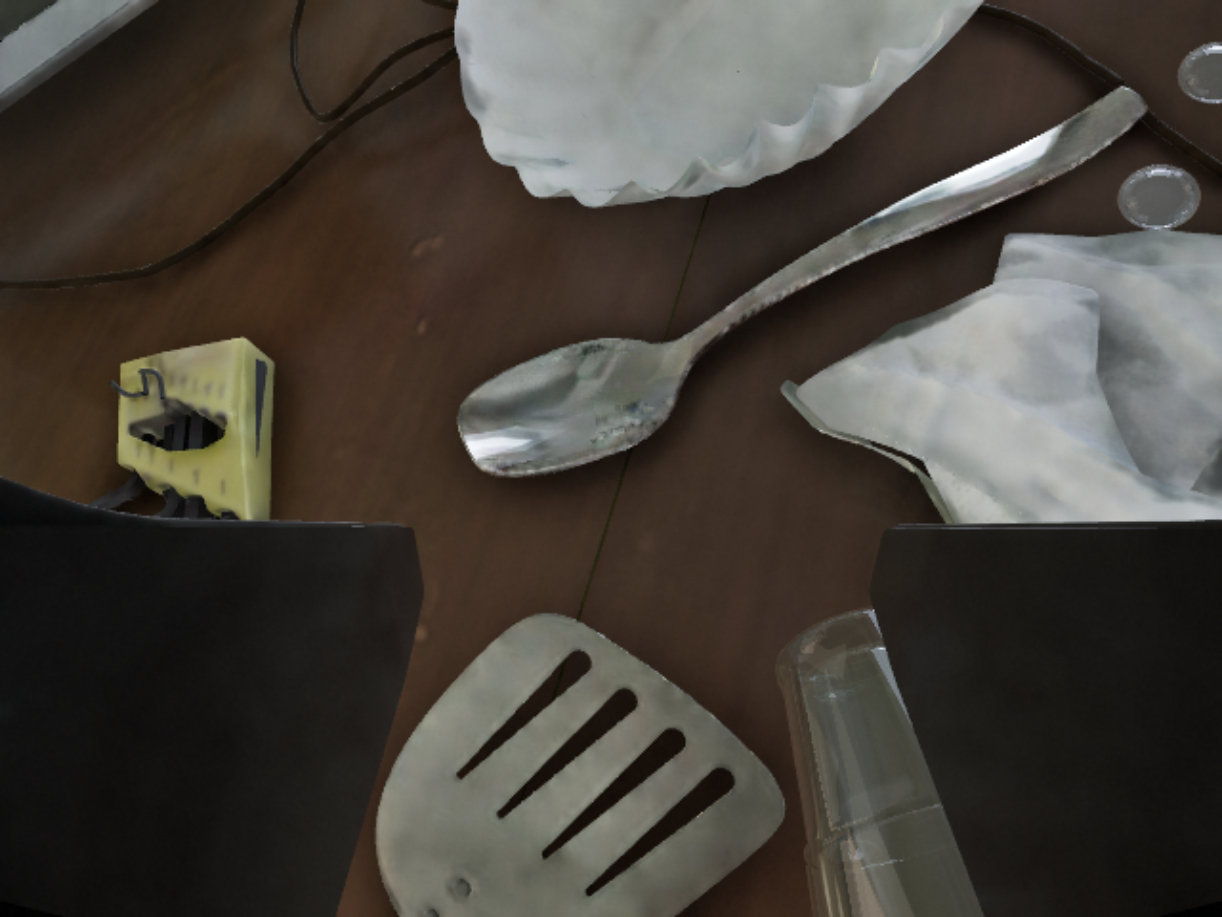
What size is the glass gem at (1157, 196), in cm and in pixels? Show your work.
Actual span ≈ 1.8 cm
Endpoints: (1134, 173), (1183, 222)
Span in pixels = √((1183 - 1134)² + (222 - 173)²) = 69 px
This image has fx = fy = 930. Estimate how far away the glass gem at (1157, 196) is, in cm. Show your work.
Distance = focal length · actual span / span in pixels = 930 · 1.8 / 69 = 24.3 cm
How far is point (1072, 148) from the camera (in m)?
0.260
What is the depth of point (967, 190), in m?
0.257
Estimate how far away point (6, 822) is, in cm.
4.2
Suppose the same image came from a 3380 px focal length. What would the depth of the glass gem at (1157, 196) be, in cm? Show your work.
Distance = focal length · actual span / span in pixels = 3380 · 1.8 / 69 = 88.2 cm
